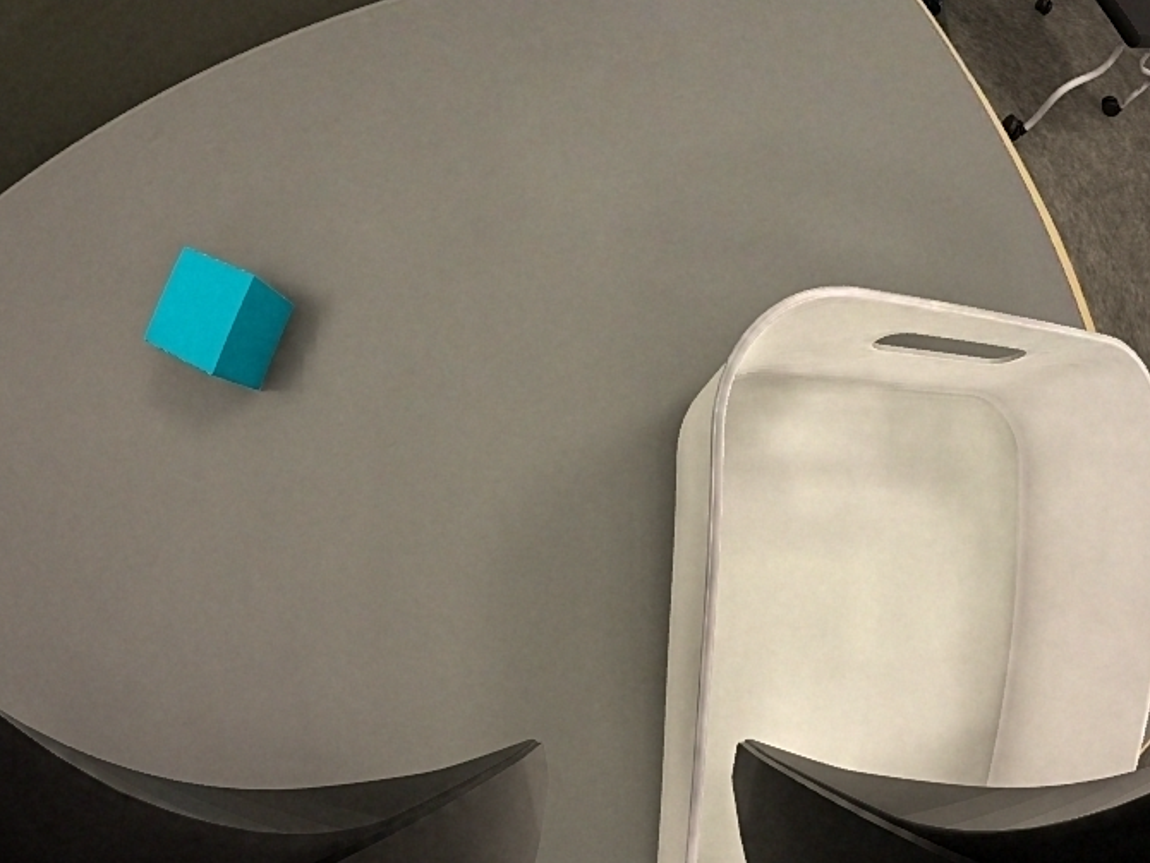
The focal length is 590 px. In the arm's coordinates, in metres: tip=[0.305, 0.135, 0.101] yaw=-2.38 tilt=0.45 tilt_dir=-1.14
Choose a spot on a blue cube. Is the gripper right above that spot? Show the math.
Blue cube: at (203, 321)
Where the gripper would land: (586, 604)
Offset right in the image ≈ -0.147 m
Offset up in the image ≈ 0.102 m
Image right, in the arm's axes = (cos(yaw), sin(yaw)) = (cos(-2.38), sin(-2.38)) = (-0.724, -0.690)
Image up, in the arm's axes = (-sin(yaw), cos(yaw)) = (0.690, -0.724)
Move = offset right * image right + offset up * image up = -0.147 * (-0.724, -0.690) + 0.102 * (0.690, -0.724) = (0.177, 0.028) m
Goal = tip + move = (0.305, 0.135) + (0.177, 0.028) = (0.482, 0.163) m
Distance to move = sqrt(0.177^2 + 0.028^2) = 0.179 m
Lined up (within 0.02 m)? 0.179 >= 0.02, so no
